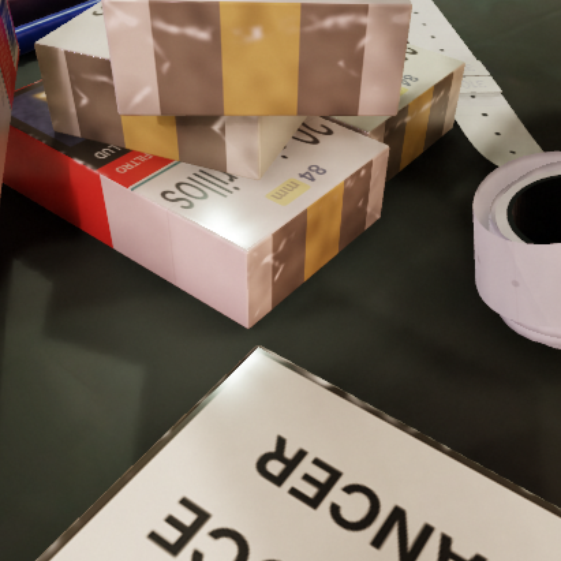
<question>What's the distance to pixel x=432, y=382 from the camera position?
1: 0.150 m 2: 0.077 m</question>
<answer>1: 0.150 m</answer>
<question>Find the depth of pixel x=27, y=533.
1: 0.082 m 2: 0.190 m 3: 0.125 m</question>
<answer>3: 0.125 m</answer>
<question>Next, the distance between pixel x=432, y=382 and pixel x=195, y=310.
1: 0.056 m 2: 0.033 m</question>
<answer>1: 0.056 m</answer>
